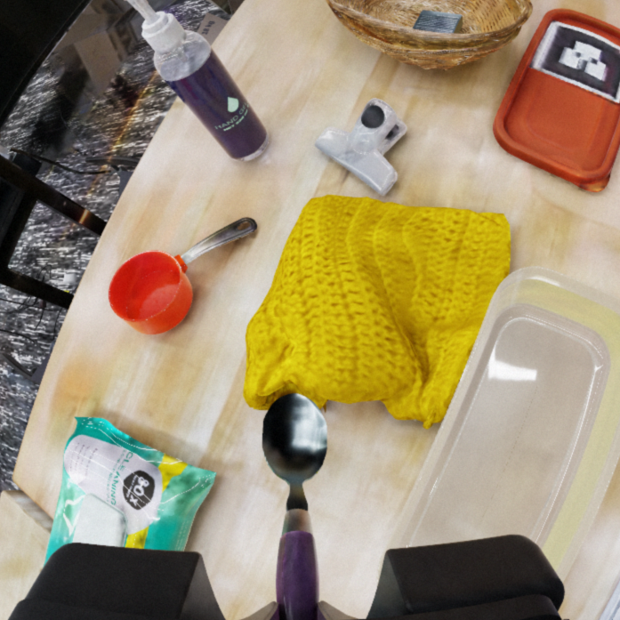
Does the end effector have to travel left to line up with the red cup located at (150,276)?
Yep

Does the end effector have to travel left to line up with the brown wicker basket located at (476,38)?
Nope

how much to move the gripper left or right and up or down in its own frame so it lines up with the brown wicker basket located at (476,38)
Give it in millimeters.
Move 148 mm right and 290 mm up.

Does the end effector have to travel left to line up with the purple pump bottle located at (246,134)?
Yep

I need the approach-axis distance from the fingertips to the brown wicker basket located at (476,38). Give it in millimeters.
235 mm forward.

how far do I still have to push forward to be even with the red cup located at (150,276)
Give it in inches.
12 in forward.

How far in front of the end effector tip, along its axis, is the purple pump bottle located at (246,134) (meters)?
Roughly 0.32 m ahead of the tips.

